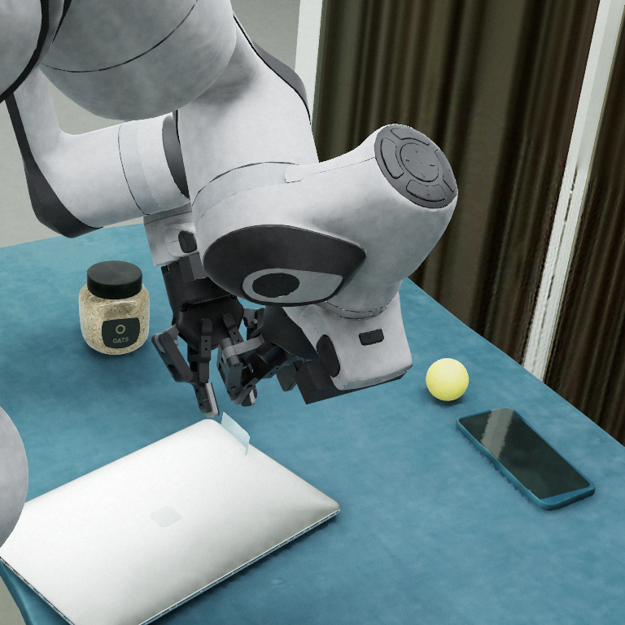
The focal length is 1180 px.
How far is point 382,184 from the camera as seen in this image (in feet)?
2.561

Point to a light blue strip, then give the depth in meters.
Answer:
(244, 439), 1.286 meters

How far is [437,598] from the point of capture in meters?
1.121

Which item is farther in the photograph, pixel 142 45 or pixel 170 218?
pixel 170 218

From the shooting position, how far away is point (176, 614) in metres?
1.074

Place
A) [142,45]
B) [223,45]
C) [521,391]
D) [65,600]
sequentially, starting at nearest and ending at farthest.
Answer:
[142,45] → [223,45] → [65,600] → [521,391]

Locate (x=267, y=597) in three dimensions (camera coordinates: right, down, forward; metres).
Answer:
(-0.042, 0.267, 1.103)

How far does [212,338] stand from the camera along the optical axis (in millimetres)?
1279

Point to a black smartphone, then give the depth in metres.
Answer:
(509,430), 1.362 metres

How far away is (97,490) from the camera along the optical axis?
1.200 meters

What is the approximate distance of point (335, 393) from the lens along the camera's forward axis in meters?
0.918

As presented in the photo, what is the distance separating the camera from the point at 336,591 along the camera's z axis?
44.02 inches

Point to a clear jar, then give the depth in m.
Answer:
(102, 325), 1.418 m

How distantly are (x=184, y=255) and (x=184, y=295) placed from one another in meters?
0.047

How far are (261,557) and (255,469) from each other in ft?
0.439

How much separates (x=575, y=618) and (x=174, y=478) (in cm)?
42.4

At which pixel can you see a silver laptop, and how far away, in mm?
(171, 527), 1156 mm

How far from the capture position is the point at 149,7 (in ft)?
1.823

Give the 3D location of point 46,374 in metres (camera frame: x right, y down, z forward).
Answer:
(-0.316, 0.074, 1.399)

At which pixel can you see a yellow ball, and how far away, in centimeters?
[442,386], 139.5 centimeters

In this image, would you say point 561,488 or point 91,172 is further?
point 561,488

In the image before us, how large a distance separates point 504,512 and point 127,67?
80.0 cm
